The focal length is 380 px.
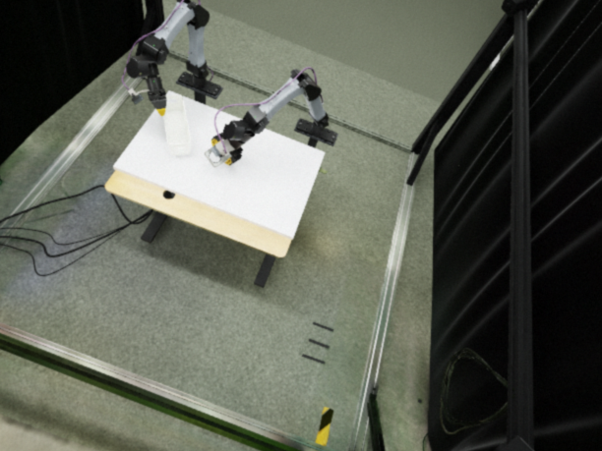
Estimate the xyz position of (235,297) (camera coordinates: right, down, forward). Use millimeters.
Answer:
(-354, 388, 2058)

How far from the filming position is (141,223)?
214.4 cm

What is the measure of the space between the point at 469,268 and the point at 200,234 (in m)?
1.441

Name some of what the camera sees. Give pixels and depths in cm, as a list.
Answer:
- long white plastic bin (176,134): 171.1 cm

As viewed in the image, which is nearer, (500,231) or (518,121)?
(518,121)

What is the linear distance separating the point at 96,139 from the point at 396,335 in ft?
7.050

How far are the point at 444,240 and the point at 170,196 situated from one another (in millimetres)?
1601

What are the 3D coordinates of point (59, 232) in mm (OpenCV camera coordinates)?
(-1290, 37, 2027)

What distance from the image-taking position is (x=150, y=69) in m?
1.446

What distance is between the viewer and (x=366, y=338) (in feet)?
6.890

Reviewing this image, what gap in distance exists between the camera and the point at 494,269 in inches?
61.50

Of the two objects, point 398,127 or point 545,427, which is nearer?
point 545,427

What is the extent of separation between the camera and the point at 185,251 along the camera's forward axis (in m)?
2.122

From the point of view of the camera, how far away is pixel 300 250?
2.272m

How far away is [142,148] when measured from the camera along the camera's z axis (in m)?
1.643

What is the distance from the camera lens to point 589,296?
0.997 m

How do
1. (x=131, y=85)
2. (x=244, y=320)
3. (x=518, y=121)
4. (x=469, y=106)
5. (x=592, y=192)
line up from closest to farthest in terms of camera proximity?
(x=592, y=192) < (x=518, y=121) < (x=244, y=320) < (x=469, y=106) < (x=131, y=85)

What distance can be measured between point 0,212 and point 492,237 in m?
2.457
